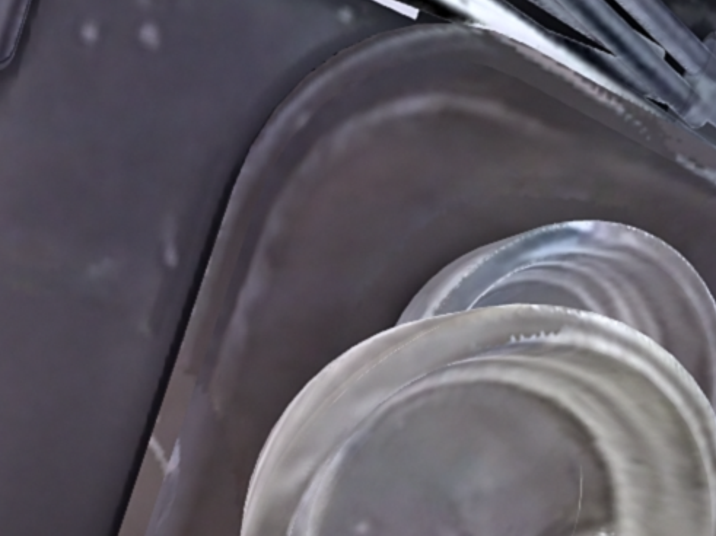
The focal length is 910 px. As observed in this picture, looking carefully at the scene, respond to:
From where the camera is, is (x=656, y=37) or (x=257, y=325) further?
(x=656, y=37)

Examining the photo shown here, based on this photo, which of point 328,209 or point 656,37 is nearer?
point 328,209

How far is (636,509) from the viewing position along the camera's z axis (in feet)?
0.650

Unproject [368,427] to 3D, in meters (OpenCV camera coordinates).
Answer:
(0.002, 0.033, 0.184)

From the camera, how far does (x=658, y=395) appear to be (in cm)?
17.8

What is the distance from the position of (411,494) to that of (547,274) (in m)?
0.094

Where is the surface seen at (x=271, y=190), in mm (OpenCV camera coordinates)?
(-22, -20, 231)

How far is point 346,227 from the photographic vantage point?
0.250 m

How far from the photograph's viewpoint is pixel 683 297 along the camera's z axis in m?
0.257

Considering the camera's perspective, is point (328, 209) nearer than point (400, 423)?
No

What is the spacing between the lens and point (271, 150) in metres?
0.225

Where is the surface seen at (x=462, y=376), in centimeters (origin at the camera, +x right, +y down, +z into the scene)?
(2.1, 2.2, 18.8)

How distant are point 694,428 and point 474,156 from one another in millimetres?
107

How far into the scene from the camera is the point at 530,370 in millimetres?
189

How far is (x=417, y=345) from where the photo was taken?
15.8 centimetres

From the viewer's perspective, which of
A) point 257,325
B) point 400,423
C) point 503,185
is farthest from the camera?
point 503,185

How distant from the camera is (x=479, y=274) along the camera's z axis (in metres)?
0.230

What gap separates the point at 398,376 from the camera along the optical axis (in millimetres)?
157

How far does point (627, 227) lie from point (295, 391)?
0.098 m

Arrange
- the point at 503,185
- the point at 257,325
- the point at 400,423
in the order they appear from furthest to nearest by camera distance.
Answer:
1. the point at 503,185
2. the point at 257,325
3. the point at 400,423

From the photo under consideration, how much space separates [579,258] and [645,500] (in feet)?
0.245

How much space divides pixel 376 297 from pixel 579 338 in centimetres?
9.4

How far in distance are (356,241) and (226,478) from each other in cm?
7.5
